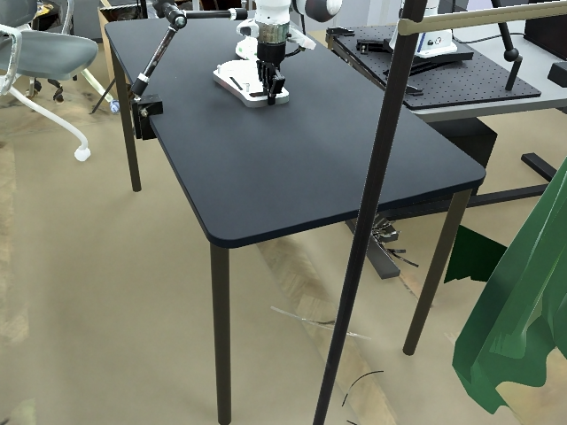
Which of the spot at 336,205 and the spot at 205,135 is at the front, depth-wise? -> Should be the spot at 336,205.
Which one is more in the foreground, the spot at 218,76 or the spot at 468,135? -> It's the spot at 218,76.
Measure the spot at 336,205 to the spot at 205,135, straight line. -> Straight line: 0.40 m.
